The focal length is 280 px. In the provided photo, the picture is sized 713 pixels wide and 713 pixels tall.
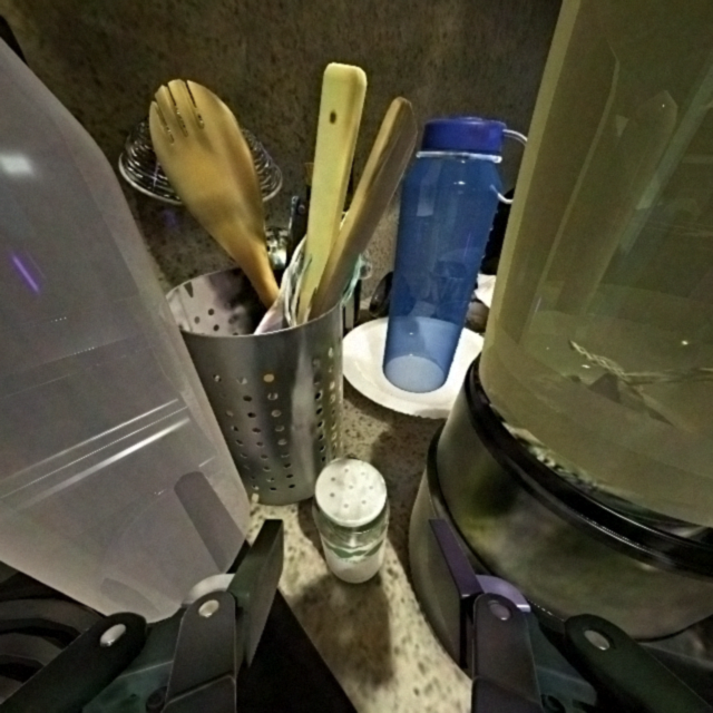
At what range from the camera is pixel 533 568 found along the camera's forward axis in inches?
4.55

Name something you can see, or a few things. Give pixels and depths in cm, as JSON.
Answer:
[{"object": "seasoning shaker", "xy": [355, 562], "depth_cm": 17.2}, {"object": "brown wooden spatula", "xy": [391, 130], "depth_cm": 11.1}, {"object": "wire skimmer", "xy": [135, 135], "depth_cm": 22.8}, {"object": "blue water bottle", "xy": [437, 251], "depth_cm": 26.0}, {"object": "wooden utensil", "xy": [339, 86], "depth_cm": 11.5}, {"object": "wooden salad fork", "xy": [223, 178], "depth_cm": 17.4}]

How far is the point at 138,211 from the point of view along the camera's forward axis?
0.29 m

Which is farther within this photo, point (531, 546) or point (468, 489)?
point (468, 489)

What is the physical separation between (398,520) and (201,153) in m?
0.31

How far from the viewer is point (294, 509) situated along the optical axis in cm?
24.8

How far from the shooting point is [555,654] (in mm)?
64

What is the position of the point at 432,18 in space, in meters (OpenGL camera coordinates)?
(0.123, 0.544, -0.446)

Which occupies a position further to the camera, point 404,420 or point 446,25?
point 446,25

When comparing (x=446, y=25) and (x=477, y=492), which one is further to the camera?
(x=446, y=25)

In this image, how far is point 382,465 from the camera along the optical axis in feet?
0.94

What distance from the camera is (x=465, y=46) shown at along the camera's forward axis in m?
0.52

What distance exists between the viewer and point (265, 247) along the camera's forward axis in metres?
0.20

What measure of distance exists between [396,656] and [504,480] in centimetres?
15.7

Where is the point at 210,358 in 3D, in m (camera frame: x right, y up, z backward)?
(-0.082, -0.001, -0.154)

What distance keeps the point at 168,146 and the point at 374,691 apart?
0.35m

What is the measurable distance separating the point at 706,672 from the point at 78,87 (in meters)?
0.52

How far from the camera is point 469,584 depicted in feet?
0.26
